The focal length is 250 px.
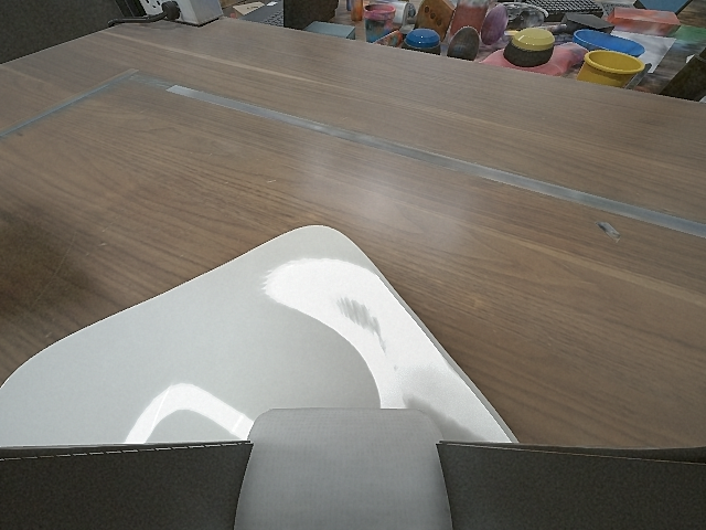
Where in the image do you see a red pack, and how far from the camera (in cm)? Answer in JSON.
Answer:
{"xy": [627, 20], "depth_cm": 59.5}

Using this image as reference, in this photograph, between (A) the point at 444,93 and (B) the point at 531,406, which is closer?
(B) the point at 531,406

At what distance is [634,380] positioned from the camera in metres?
0.15

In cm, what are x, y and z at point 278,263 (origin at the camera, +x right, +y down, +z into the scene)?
(-5.2, -0.1, 17.3)

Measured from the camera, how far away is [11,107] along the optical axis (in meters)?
0.32

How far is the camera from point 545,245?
0.662 ft

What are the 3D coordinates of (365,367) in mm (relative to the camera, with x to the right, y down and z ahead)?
(7, 60, 146)

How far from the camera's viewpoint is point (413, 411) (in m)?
0.07

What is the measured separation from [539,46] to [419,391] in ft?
2.02

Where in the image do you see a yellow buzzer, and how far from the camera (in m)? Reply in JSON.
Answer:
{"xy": [531, 49], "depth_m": 0.442}

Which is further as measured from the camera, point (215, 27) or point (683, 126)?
point (215, 27)

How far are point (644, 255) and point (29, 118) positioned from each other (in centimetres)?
65.6

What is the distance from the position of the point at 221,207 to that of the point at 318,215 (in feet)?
0.29

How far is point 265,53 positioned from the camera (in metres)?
0.41

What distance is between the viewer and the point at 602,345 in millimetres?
160

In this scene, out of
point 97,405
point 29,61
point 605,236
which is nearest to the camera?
point 97,405

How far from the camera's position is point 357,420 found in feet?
0.20

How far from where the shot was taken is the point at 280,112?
31.2cm
